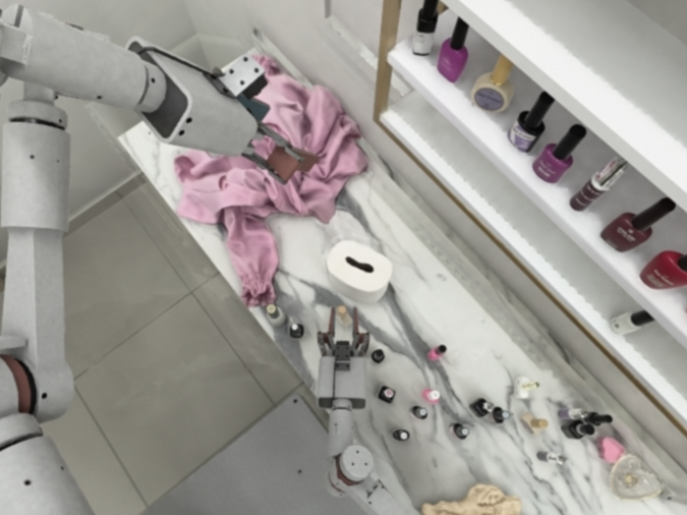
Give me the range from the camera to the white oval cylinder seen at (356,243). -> It's about 950 millimetres away.
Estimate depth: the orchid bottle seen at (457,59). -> Depth: 536 millimetres.
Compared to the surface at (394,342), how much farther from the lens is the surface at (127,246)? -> Close to 981 millimetres.
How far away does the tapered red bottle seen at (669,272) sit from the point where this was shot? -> The depth is 448 millimetres.
